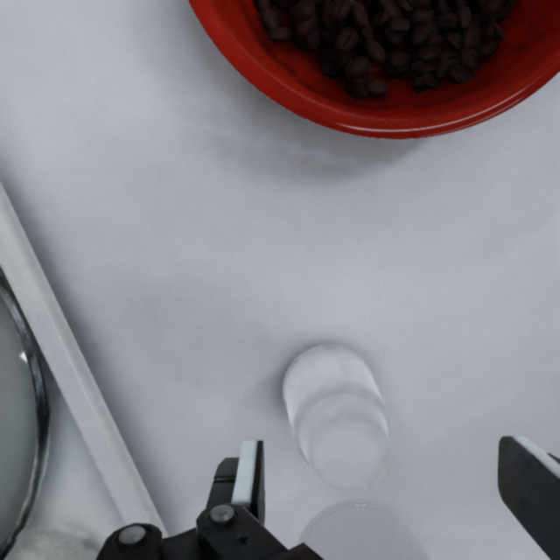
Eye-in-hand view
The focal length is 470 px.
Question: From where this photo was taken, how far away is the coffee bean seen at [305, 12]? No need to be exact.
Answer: 19 cm.

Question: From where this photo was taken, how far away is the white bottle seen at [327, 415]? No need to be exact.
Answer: 17 cm.

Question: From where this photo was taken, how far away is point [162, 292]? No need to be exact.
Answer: 23 cm.

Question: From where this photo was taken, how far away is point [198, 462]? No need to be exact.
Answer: 24 cm.

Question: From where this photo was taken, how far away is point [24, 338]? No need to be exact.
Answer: 22 cm.

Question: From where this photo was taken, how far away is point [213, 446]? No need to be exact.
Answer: 24 cm.

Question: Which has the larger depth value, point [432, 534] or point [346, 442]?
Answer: The farther one is point [432, 534].

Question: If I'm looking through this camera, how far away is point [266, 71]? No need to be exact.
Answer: Roughly 17 cm.

